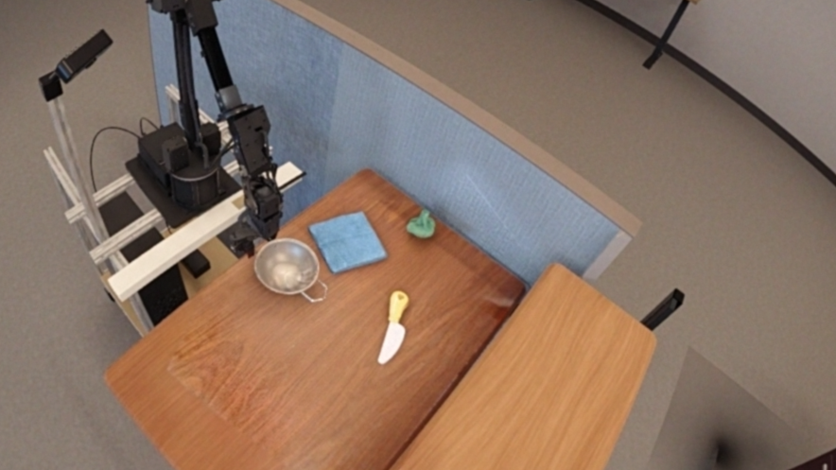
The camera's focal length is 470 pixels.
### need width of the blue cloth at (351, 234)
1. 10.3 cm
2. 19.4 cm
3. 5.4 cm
1

